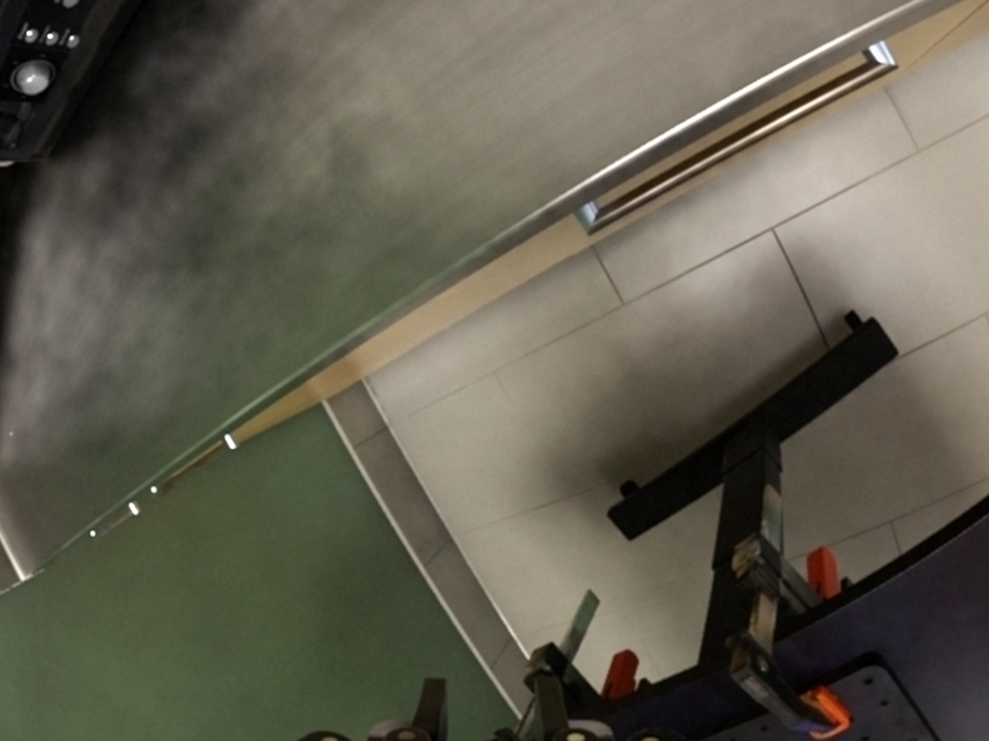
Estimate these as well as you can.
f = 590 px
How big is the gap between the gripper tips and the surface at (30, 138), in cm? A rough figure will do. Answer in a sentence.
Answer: From the end effector fingertips to the surface at (30, 138) it is 40 centimetres.
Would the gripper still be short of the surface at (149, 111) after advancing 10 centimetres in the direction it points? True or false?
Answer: false
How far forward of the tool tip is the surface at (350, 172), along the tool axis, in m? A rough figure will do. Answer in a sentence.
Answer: The remaining forward travel before the fingers are even with the surface at (350, 172) is 0.03 metres.
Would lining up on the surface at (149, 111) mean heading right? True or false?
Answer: false
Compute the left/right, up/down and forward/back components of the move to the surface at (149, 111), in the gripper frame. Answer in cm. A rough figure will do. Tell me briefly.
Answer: Go 18 centimetres left, 25 centimetres up and 6 centimetres forward.
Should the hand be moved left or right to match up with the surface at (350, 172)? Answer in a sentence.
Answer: Relative to my fingers, the surface at (350, 172) is on my left.
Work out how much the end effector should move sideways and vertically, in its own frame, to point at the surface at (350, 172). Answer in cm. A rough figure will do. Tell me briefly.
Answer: The gripper should go 5 centimetres left and 19 centimetres up.
